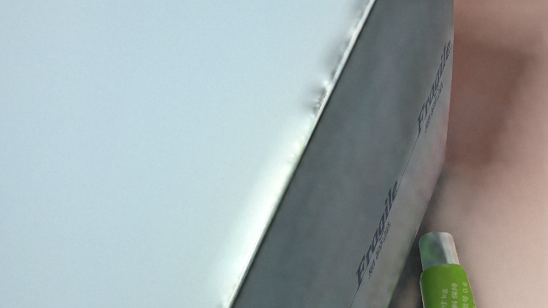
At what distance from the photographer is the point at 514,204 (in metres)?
0.640

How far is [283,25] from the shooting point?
390 mm

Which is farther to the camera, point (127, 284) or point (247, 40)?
point (247, 40)

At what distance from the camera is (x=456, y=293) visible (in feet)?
1.950

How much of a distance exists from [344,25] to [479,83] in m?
0.320

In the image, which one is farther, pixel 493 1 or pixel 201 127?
pixel 493 1

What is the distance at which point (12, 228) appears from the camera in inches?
14.20

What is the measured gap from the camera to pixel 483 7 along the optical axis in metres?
0.717

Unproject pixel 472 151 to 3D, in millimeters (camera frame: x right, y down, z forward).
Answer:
(125, -1, 662)

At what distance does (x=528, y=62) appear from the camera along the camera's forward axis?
2.261ft

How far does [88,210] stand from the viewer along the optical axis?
0.360 metres

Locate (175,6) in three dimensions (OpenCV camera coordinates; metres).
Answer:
(-0.037, -0.056, 0.401)

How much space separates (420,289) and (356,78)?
255 mm

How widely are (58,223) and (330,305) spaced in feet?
0.442

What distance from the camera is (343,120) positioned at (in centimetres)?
39.5

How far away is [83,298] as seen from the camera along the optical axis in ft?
1.129

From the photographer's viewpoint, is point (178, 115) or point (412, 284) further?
point (412, 284)

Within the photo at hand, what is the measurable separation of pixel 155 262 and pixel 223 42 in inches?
3.56

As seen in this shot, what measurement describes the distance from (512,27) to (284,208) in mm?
393

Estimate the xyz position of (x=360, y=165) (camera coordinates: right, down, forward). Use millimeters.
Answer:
(36, 5, 430)

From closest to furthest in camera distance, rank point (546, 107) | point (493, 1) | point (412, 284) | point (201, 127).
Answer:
point (201, 127), point (412, 284), point (546, 107), point (493, 1)

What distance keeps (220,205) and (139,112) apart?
0.050 m

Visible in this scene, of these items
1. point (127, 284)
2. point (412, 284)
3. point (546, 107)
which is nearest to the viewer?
point (127, 284)
